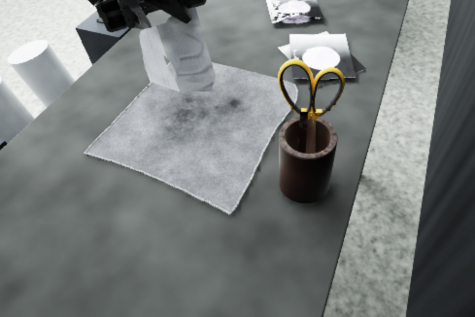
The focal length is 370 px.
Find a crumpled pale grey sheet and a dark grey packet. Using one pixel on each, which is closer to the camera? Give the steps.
Crumpled pale grey sheet: pixel (188, 44), depth ≈ 49.8 cm
Dark grey packet: pixel (297, 14), depth ≈ 88.6 cm
Depths: 49.8 < 88.6
Answer: crumpled pale grey sheet
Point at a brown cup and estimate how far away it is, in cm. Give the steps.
Pixel: (296, 182)
Edge pixels: (278, 159), (334, 159)
Apparent size = 334 - 278 = 56 px
Actual size ≈ 7.7 cm
Depth = focal length * actual size / apparent size = 370 * 7.7 / 56 = 50.9 cm
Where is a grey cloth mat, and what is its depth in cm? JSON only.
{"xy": [170, 127], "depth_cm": 69.0}
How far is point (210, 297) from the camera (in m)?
0.485
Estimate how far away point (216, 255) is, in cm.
52.3
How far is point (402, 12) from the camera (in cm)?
91.3
